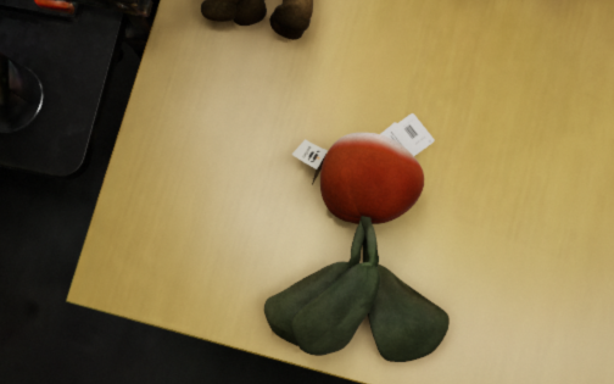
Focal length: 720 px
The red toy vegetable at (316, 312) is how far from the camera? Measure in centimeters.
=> 55.2 cm
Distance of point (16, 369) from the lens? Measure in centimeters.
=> 132.7 cm
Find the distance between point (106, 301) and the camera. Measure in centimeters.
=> 61.4 cm
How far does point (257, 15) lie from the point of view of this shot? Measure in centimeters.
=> 63.5 cm
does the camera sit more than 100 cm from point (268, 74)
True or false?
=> false
